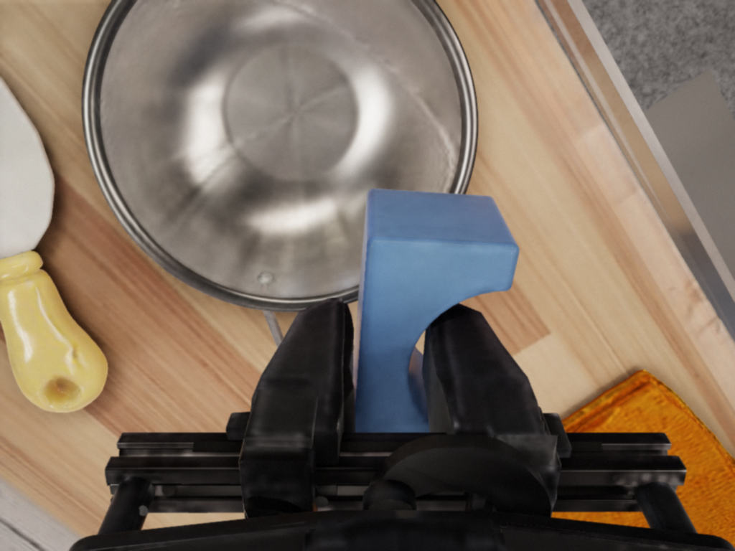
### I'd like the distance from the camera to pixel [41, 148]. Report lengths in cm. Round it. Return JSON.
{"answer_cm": 19}

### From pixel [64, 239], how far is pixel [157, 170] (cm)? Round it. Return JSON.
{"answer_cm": 5}

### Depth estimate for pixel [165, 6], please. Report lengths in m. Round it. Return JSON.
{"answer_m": 0.16}

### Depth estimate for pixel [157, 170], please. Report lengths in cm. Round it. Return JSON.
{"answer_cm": 18}

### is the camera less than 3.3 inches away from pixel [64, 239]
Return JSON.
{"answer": false}

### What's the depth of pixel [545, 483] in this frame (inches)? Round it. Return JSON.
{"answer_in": 4}

